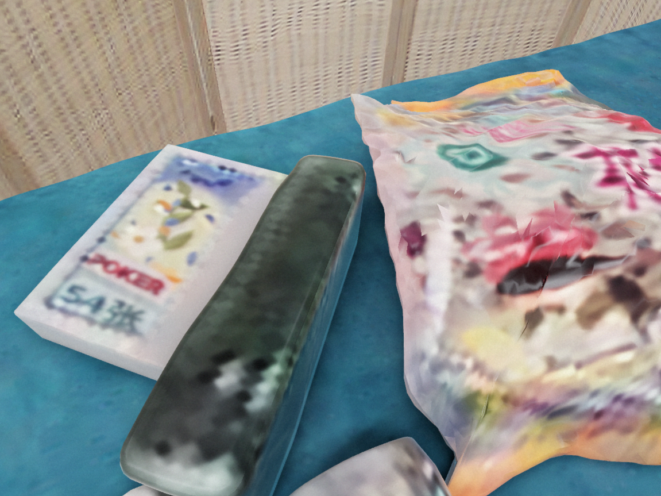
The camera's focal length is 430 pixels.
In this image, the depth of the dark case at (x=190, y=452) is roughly 9.1 centimetres.
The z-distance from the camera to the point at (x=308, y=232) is 12.8 centimetres.
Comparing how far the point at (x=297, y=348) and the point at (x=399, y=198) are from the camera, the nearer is the point at (x=297, y=348).
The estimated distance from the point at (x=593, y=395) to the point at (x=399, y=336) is 6.0 centimetres.
